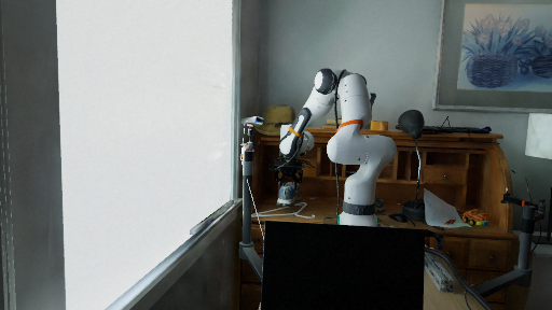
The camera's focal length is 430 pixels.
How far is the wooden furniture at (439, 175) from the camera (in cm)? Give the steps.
Physical span ≈ 21.5 cm
Edge pixels: (423, 175), (466, 177)
Span in the image = √((466 − 423)² + (177 − 175)²) = 43 px
Distance = focal length × physical span / span in the image = 430 × 21.5 / 43 = 215.0 cm
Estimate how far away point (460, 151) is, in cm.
226.2
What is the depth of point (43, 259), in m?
0.741
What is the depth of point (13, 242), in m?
0.671
